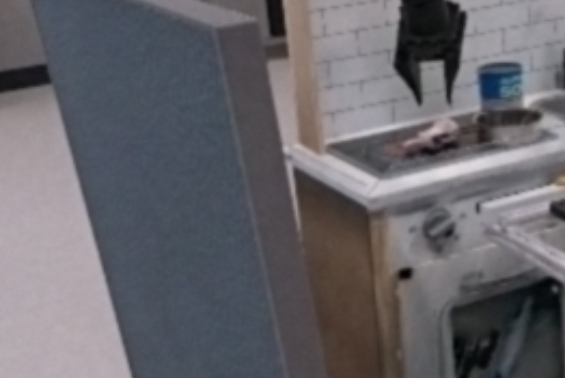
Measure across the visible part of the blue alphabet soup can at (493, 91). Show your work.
Physical size ≈ 6.3 cm
Edge pixels: (478, 93), (522, 88)
Size in the image = √((522 - 478)² + (93 - 88)²) = 44 px
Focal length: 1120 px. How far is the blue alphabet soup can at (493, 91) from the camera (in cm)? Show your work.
Depth = focal length · physical size / size in the image = 1120 · 6.3 / 44 = 160.4 cm
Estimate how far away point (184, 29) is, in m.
1.18
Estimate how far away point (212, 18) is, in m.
1.11
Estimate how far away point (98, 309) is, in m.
2.84
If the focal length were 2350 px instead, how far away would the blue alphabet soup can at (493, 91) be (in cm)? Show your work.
Depth = focal length · physical size / size in the image = 2350 · 6.3 / 44 = 336.5 cm
